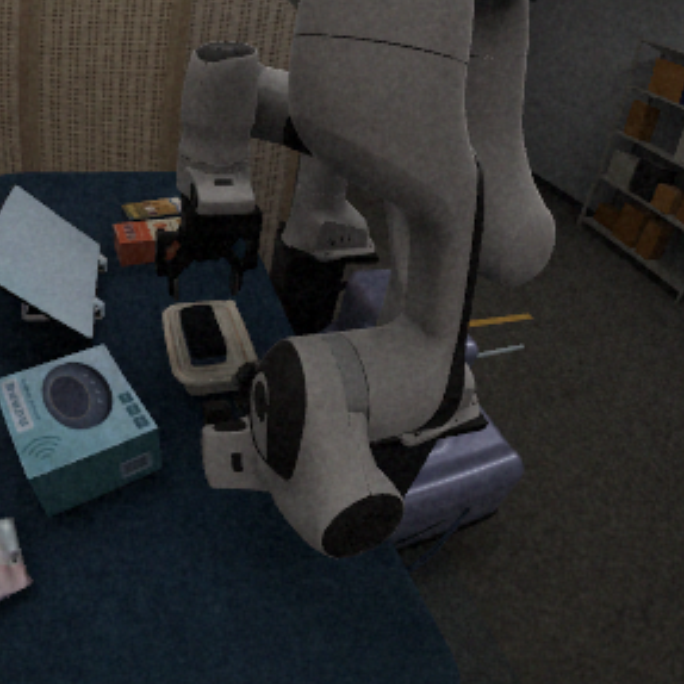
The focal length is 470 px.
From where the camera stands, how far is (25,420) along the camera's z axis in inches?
17.78

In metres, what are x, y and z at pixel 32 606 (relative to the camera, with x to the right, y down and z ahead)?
(-0.317, 0.305, 0.373)

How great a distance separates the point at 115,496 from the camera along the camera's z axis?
1.674ft

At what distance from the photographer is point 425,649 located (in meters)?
0.448

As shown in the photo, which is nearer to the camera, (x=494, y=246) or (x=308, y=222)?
(x=494, y=246)

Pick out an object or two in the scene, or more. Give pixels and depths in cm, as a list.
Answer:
- dark eraser [208, 344]: 65.4 cm
- whiteboard [36, 260]: 63.8 cm
- teal box [98, 437]: 47.1 cm

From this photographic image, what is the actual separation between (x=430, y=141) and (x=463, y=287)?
0.131 metres

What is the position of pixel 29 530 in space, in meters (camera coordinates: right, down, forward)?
(-0.354, 0.241, 0.437)

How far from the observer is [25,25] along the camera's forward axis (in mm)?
946

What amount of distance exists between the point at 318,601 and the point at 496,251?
42.3cm

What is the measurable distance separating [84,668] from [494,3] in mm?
728

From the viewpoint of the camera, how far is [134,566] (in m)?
0.453

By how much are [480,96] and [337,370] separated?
0.276 metres

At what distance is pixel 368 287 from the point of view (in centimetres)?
93.7

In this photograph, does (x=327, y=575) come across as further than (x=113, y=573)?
Yes

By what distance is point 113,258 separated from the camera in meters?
0.872

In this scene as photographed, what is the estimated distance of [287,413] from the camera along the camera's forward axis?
329mm
